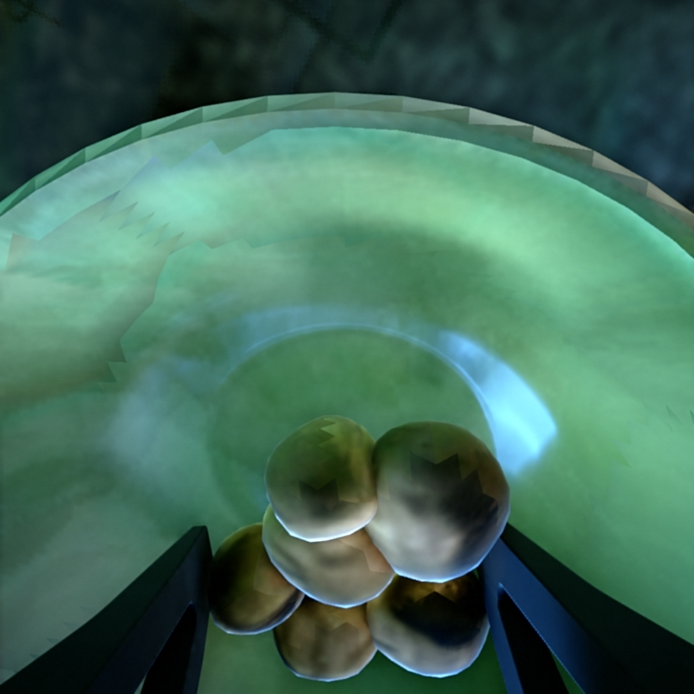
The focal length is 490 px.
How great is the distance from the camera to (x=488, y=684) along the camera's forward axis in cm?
13.4

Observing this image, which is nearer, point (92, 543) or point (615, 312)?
point (615, 312)

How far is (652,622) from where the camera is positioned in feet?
0.211

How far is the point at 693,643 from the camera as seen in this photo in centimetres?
10.5

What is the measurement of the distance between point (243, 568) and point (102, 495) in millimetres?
52

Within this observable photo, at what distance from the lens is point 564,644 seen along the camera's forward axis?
69mm

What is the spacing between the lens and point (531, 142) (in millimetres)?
60

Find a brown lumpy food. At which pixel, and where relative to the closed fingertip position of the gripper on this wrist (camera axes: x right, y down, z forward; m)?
[375, 581], offset (0.006, 0.000, -0.019)

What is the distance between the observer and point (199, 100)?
10.9 centimetres

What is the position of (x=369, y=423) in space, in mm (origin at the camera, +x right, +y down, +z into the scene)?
(6, 21, 131)

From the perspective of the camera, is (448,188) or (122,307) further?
(122,307)

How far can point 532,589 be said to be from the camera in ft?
0.259

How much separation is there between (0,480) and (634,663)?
118mm

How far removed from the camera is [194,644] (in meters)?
0.092

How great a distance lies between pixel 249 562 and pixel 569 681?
0.091 meters

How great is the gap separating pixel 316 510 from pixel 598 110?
0.102m

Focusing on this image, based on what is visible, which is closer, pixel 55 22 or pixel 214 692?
pixel 55 22

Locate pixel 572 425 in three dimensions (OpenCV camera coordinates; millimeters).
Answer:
(54, 19, 118)
